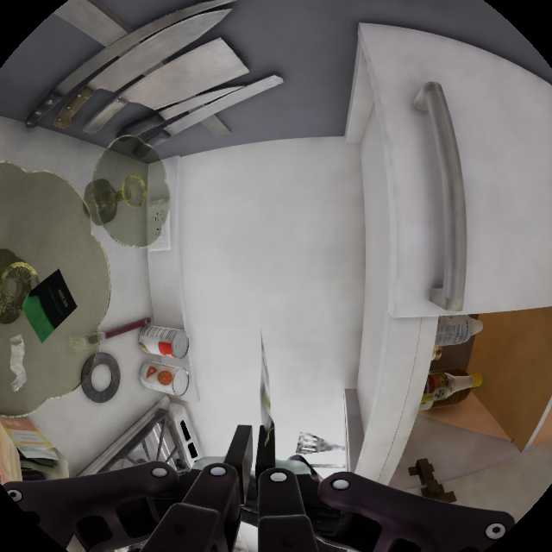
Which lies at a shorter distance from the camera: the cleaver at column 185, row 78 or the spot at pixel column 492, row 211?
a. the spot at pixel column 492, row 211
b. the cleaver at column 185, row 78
a.
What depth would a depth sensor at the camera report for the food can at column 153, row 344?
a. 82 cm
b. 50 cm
b.
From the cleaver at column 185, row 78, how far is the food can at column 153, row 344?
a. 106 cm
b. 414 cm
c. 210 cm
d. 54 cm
d.
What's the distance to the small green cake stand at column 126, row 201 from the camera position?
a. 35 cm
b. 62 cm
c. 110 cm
a.
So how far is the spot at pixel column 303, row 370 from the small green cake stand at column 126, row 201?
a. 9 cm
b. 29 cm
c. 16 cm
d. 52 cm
d.
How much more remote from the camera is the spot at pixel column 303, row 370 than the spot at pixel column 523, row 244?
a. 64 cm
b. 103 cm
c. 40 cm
c.
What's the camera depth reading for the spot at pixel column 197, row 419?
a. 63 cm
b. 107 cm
a.
